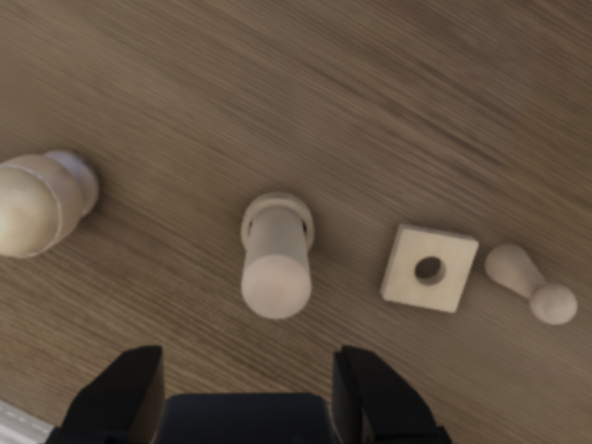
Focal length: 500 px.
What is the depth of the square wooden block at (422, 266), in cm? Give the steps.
True size ≈ 4.5 cm
Endpoints: (388, 260), (468, 275)
Size in the image = √((468 − 388)² + (275 − 260)²) = 81 px
Depth = focal length × true size / size in the image = 500 × 4.5 / 81 = 27.8 cm
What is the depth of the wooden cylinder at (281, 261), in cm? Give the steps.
True size ≈ 2.7 cm
Endpoints: (244, 261), (307, 261)
Size in the image = 307 − 244 = 63 px
Depth = focal length × true size / size in the image = 500 × 2.7 / 63 = 21.4 cm
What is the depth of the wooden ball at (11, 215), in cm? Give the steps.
True size ≈ 4.1 cm
Endpoints: (11, 168), (11, 256)
Size in the image = 256 − 168 = 88 px
Depth = focal length × true size / size in the image = 500 × 4.1 / 88 = 23.3 cm
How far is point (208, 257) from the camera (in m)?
0.302
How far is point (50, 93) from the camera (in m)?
0.281
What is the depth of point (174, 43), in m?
0.270
